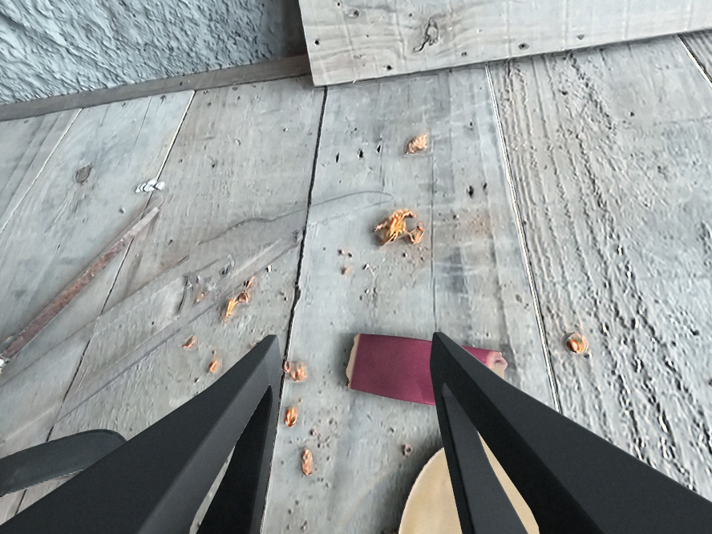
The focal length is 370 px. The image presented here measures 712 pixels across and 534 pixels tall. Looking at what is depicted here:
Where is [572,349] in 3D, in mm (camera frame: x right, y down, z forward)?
(153, 58, 269)

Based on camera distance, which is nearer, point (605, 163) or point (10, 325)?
point (605, 163)

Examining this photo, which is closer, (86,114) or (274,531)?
(274,531)

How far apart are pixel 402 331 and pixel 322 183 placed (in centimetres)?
18.9

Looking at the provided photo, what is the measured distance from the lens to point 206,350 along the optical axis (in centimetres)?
32.6

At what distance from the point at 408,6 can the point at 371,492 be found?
1.559ft

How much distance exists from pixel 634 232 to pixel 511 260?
0.329 ft

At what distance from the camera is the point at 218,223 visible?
15.70 inches

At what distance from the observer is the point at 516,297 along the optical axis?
30.1cm

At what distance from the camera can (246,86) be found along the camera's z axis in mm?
521

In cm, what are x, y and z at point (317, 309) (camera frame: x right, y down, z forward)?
(-3.4, 3.7, 32.8)

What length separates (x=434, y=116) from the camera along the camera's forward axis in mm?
422

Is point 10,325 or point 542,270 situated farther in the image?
point 10,325

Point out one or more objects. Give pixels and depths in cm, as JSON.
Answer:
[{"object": "kitchen knife", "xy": [19, 471], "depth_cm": 19.8}, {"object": "flat maroon block", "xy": [372, 374], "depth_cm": 28.0}, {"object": "small orange scrap", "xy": [398, 216], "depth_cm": 35.1}]

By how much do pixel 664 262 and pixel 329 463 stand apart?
0.295 metres

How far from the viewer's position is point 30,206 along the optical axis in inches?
18.72

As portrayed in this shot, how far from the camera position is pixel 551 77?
1.369ft

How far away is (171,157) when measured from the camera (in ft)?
1.548
